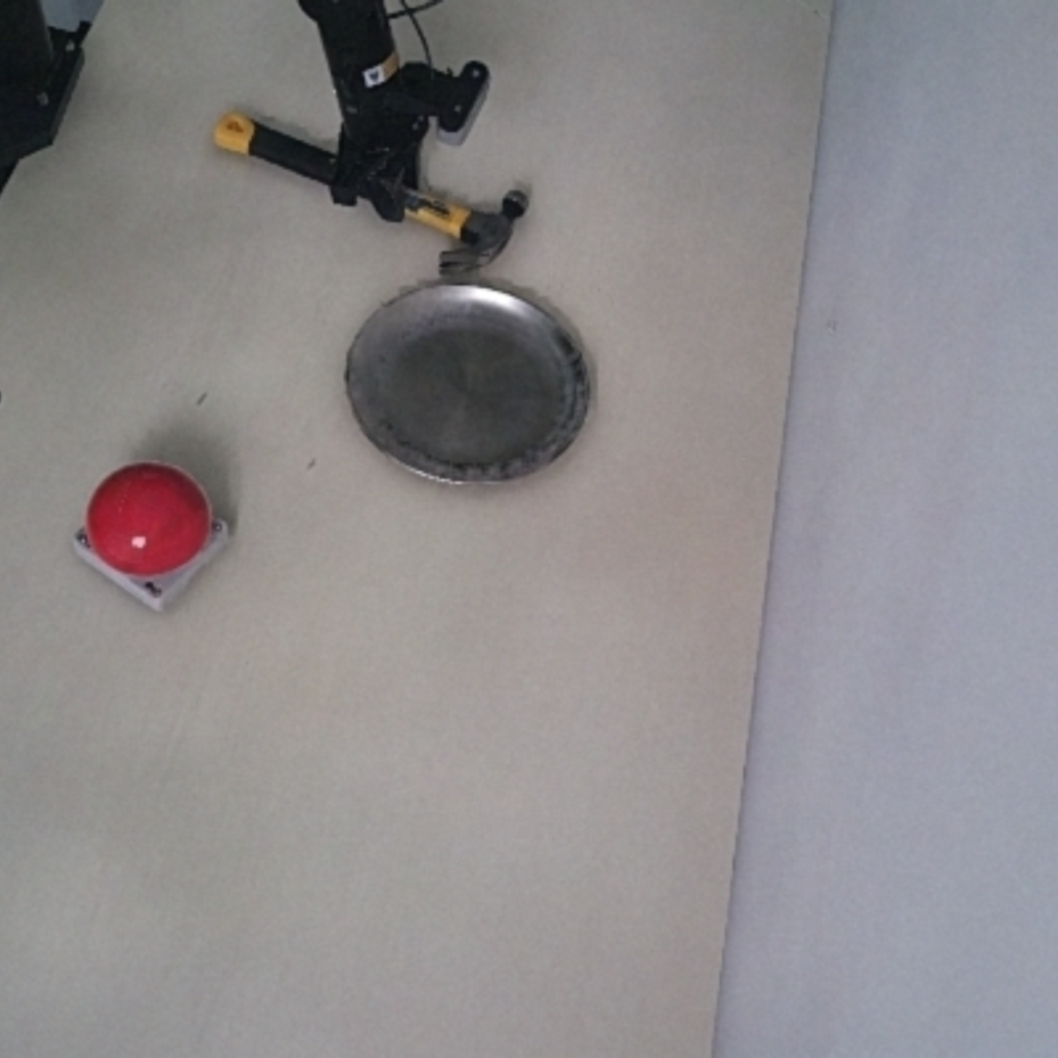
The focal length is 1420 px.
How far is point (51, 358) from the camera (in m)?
1.148
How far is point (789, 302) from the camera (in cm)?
127.9
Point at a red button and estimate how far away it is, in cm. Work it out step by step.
Pixel: (136, 535)
Endpoints: (95, 487), (203, 564)
Span in pixels = √((203 - 95)² + (564 - 487)²) = 133 px
Physical span ≈ 9.6 cm
Distance = focal length · physical span / span in pixels = 1420 · 9.6 / 133 = 102.5 cm
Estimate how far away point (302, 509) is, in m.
1.108
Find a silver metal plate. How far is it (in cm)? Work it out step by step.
Pixel: (437, 355)
Endpoints: (344, 384), (589, 384)
Span in pixels = 589 - 344 = 245 px
Physical span ≈ 20.3 cm
Distance = focal length · physical span / span in pixels = 1420 · 20.3 / 245 = 117.7 cm
